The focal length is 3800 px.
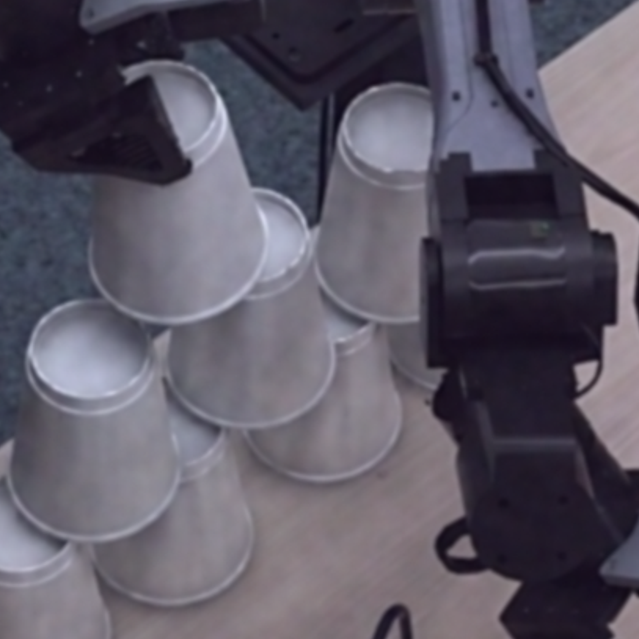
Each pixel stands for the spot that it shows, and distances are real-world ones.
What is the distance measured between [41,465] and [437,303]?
0.273m

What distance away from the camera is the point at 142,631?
2.000 m

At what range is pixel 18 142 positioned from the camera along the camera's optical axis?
167.9 cm

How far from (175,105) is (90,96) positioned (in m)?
0.105

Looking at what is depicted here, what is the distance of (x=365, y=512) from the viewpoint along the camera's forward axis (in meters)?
2.047

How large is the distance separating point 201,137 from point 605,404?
438mm

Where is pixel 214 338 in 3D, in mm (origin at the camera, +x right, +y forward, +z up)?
(-53, 1897, -9)

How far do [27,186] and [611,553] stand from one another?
1309 millimetres

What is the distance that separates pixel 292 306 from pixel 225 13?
27.4cm

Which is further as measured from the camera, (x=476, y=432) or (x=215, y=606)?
(x=215, y=606)

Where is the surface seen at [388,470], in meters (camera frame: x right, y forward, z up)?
(0.037, 2.063, -0.082)

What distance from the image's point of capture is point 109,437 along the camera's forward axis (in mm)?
1840

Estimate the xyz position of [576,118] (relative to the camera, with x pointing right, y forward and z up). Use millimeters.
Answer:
(150, 2211, 117)

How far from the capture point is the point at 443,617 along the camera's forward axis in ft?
6.592

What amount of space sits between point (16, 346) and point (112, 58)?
1260mm

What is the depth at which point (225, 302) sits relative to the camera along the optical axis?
180.7cm

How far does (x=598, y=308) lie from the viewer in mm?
1694

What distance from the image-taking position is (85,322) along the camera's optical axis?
1853mm

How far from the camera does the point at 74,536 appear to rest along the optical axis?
74.73 inches

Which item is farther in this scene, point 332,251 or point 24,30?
point 332,251
